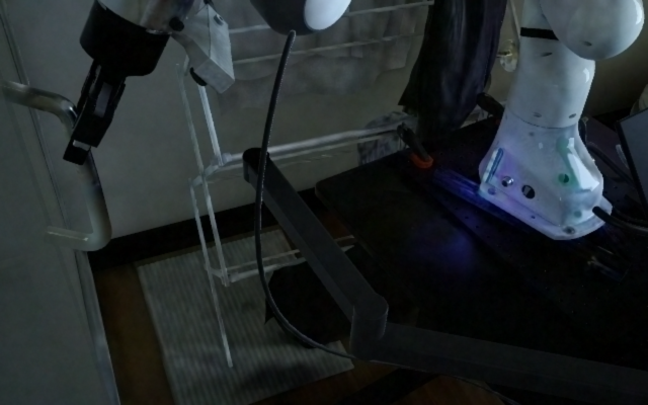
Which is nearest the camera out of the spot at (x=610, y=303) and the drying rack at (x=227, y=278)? the spot at (x=610, y=303)
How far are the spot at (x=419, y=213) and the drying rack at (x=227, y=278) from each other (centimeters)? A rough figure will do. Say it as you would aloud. fifty-six centimetres
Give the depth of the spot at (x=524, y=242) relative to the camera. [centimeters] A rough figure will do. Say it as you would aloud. one hundred five centimetres
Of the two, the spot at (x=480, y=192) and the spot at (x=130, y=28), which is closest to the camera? the spot at (x=130, y=28)
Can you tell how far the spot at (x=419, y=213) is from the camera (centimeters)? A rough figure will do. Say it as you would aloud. one hundred eleven centimetres
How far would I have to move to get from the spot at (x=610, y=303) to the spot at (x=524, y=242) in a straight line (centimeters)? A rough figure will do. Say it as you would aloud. fifteen centimetres
